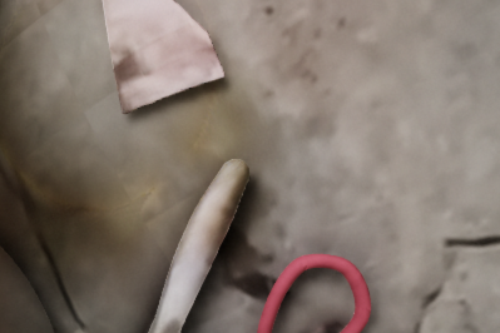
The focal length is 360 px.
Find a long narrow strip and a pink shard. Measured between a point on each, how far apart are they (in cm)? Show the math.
Long narrow strip: at (182, 274), depth ≈ 11.0 cm
Pink shard: at (178, 63), depth ≈ 11.0 cm
Offset in the image plane ≈ 6.8 cm
Depth offset = 11.0 − 11.0 = 0.0 cm
Straight-line distance = √(offset in the image plane² + depth offset²) = √(6.8² + 0.0²) = 6.8 cm
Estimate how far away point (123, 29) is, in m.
0.108
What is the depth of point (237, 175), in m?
0.109
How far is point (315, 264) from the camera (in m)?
0.116
